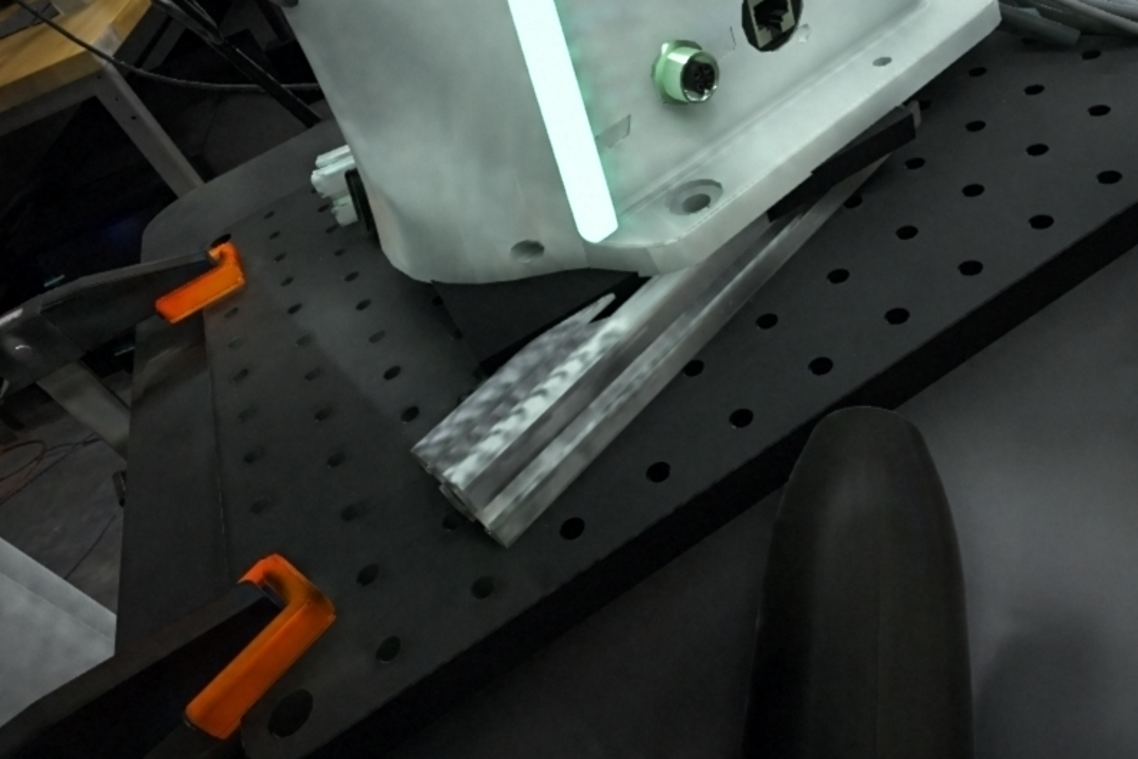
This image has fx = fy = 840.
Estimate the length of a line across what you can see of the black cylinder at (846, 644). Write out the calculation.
True size ≈ 3.8 cm
Edges: (753, 644), (970, 644)
Apparent size = 970 - 753 = 217 px
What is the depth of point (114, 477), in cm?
39.4
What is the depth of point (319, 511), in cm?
24.0
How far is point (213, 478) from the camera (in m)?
0.29
